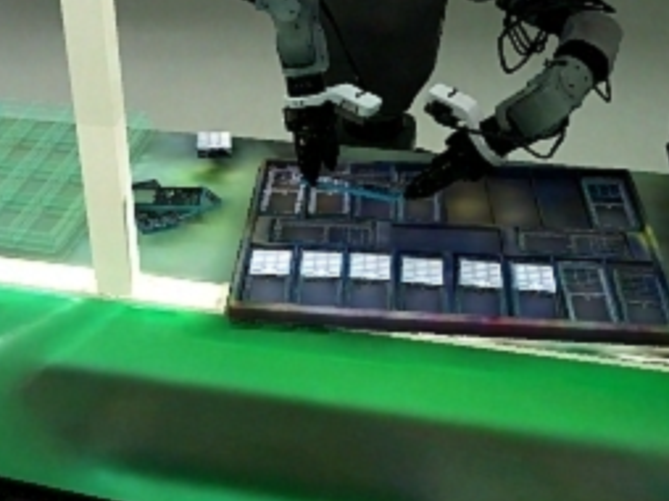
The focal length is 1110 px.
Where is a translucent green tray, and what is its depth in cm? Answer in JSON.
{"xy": [64, 201], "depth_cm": 152.4}
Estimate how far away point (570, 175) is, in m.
1.560
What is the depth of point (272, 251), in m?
1.439
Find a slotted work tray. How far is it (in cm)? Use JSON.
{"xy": [533, 191], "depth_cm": 153.6}
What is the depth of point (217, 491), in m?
1.099
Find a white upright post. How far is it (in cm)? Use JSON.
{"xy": [109, 235], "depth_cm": 133.4}
